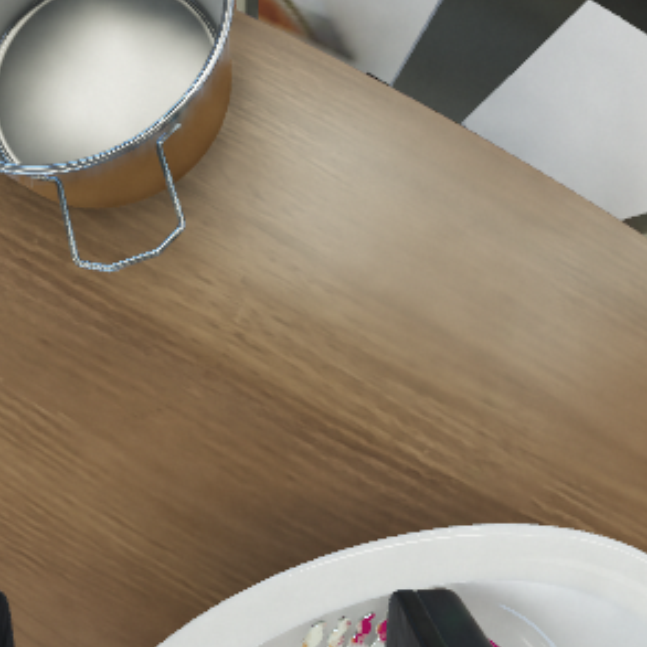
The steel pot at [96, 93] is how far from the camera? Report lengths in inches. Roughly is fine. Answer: About 8 in.
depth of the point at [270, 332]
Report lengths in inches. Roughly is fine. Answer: 9 in.
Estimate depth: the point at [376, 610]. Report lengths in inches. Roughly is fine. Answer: The camera is 9 in from the point at [376, 610].
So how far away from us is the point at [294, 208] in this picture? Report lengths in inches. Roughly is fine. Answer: It's 9 in away.
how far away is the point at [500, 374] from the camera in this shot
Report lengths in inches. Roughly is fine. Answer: Estimated at 9 in.
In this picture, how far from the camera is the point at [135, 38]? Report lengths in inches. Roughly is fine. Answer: It's roughly 9 in from the lens.
